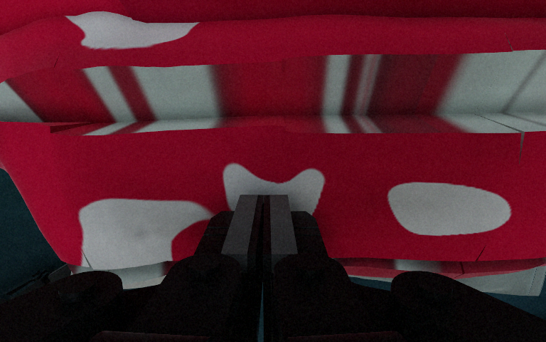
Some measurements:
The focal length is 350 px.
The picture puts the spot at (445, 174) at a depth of 9.7 centimetres.
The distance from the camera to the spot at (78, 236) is 10.6 centimetres.
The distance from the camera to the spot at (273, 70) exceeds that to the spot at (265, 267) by 3.4 centimetres.
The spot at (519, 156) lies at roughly 9.5 centimetres from the camera.
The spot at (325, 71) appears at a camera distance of 10.2 centimetres.
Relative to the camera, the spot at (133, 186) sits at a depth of 9.8 centimetres.
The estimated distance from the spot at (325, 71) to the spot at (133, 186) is 6.4 centimetres.
